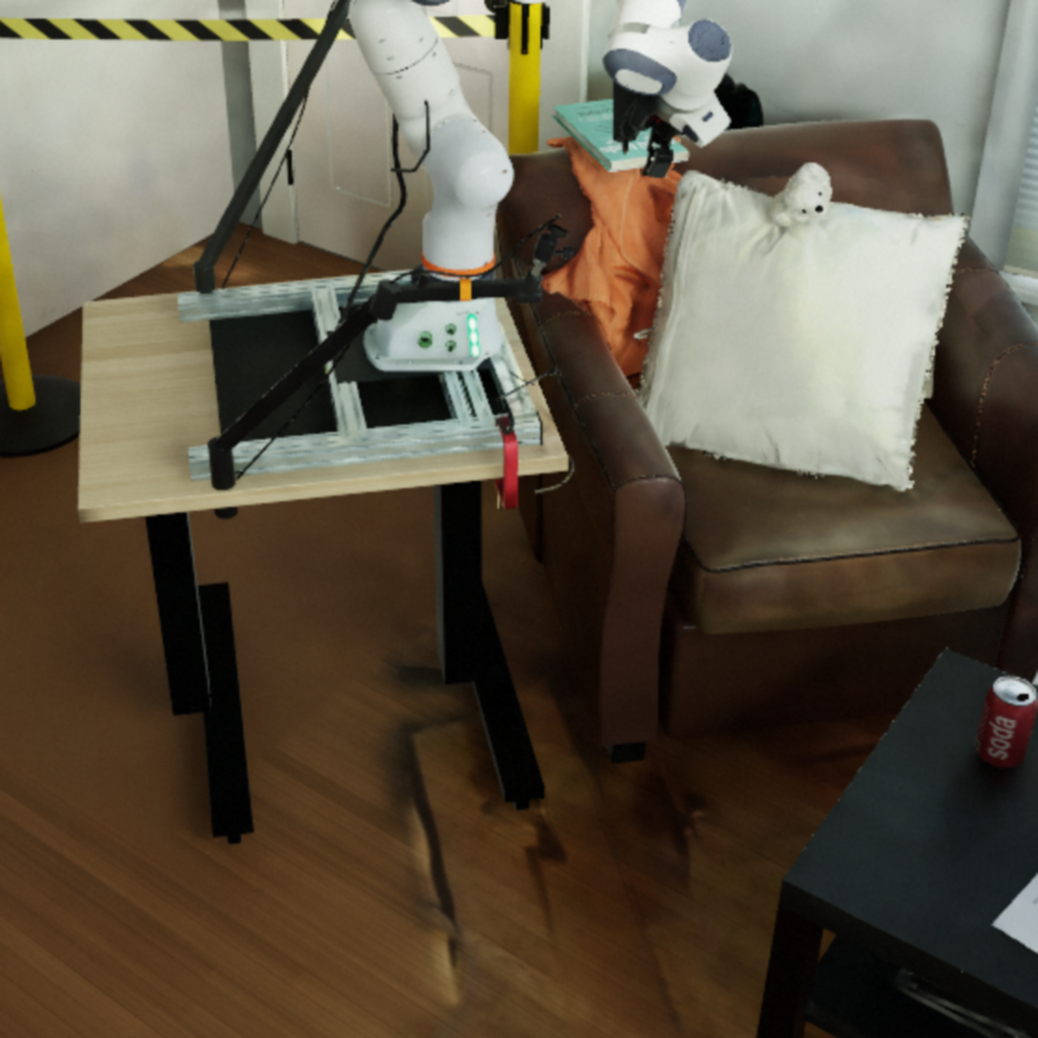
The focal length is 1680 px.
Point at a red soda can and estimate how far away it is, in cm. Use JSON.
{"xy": [1009, 709], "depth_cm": 226.1}
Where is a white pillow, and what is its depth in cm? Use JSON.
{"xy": [838, 367], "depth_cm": 275.9}
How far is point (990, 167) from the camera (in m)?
3.267
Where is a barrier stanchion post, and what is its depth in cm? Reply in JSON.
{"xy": [522, 58], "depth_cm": 336.8}
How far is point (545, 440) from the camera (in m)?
2.553
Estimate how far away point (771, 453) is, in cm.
284.0
